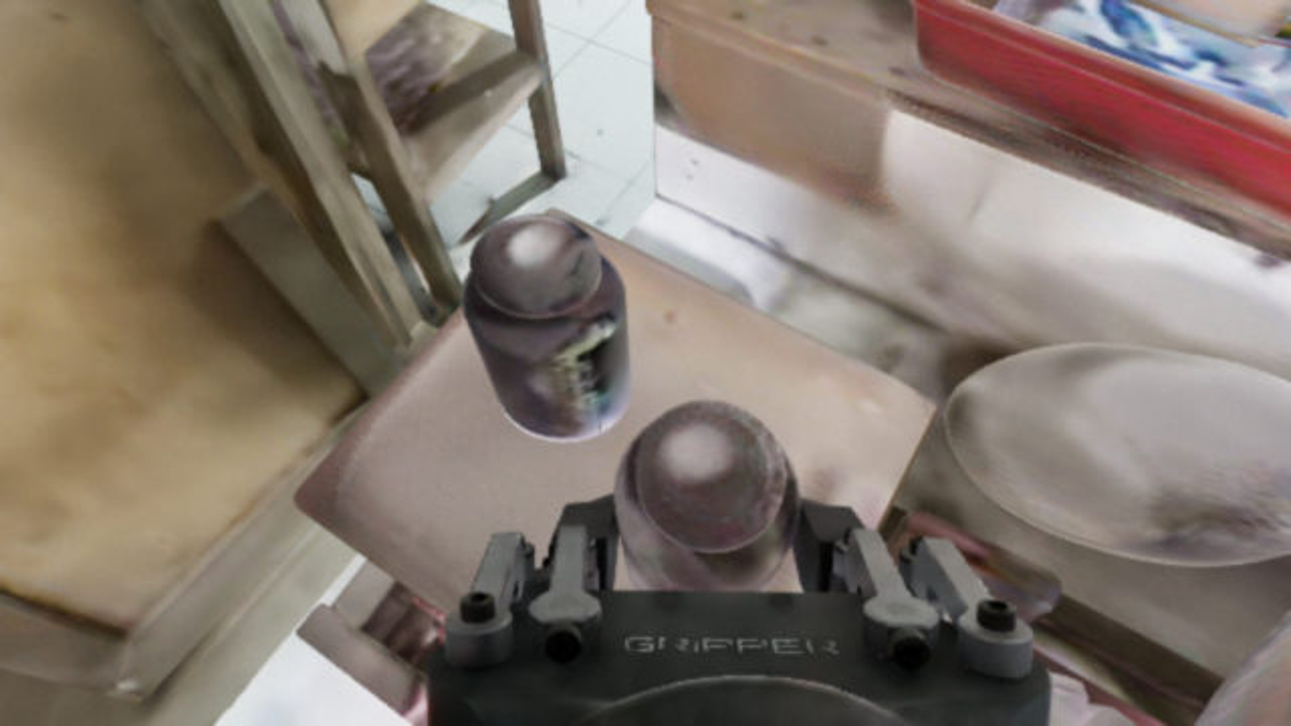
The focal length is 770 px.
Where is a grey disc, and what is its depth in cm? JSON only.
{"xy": [1019, 418], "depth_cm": 39.2}
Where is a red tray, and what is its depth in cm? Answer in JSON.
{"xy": [1078, 75], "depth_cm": 33.8}
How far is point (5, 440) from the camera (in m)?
0.903
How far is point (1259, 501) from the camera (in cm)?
34.6
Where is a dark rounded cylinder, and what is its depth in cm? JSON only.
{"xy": [723, 499], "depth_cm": 17.7}
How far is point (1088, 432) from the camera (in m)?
0.367
